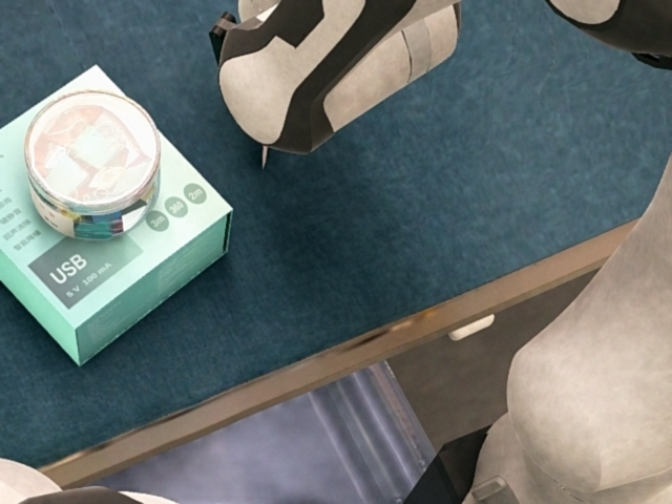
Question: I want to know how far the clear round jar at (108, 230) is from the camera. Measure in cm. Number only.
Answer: 109

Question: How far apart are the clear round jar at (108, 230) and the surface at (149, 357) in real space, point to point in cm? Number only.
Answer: 14

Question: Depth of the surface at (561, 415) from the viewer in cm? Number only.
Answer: 79

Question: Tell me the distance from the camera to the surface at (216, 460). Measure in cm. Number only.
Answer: 151

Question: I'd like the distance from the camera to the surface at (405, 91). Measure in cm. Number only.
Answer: 131

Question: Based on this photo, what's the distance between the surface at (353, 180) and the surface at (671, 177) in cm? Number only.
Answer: 57

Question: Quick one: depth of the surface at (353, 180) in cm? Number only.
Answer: 127

